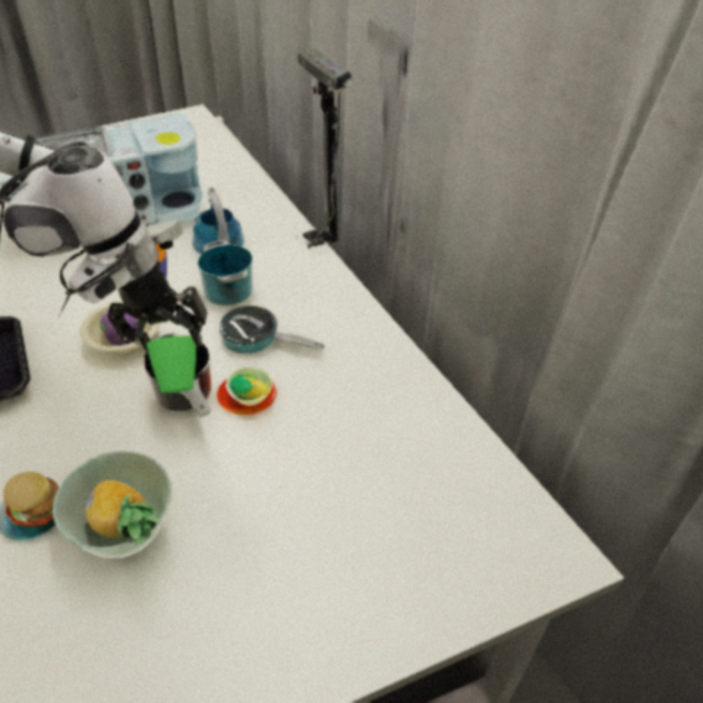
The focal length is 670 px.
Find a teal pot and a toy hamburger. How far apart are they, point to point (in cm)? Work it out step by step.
Teal pot: at (221, 279), depth ≈ 133.4 cm
Toy hamburger: at (34, 486), depth ≈ 99.6 cm
Gap across the image ≈ 43.3 cm
Depth gap = 133.4 - 99.6 = 33.8 cm
Distance = √(gap across the image² + depth gap²) = √(43.3² + 33.8²) = 54.9 cm
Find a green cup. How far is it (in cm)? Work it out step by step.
Pixel: (182, 361)
Edges: (169, 337), (179, 392)
Apparent size = √((179 - 169)² + (392 - 337)²) = 56 px
Real size ≈ 8.6 cm
Distance from the camera = focal length × real size / apparent size = 670 × 8.6 / 56 = 102.9 cm
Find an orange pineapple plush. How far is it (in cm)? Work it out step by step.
Pixel: (125, 519)
Edges: (109, 537), (133, 489)
Apparent size = √((133 - 109)² + (537 - 489)²) = 54 px
Real size ≈ 7.5 cm
Distance from the camera = focal length × real size / apparent size = 670 × 7.5 / 54 = 93.1 cm
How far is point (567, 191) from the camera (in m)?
1.09
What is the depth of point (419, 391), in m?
1.19
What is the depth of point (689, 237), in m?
0.86
